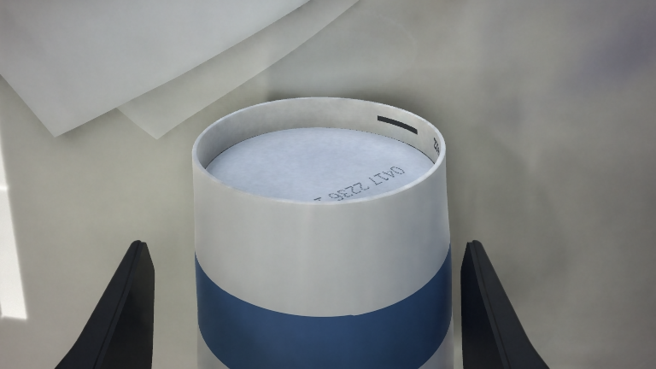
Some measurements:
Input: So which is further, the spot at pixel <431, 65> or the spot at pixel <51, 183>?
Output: The spot at pixel <51, 183>, by depth.
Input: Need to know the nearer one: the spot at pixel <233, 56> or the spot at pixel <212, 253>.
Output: The spot at pixel <212, 253> sits closer.
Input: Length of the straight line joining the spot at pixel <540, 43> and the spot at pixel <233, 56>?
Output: Looks like 82 millimetres.
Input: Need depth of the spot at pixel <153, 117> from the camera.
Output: Estimated at 169 millimetres.
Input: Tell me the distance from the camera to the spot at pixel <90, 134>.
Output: I'd estimate 174 millimetres.
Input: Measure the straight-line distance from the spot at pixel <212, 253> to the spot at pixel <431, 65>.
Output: ~78 millimetres
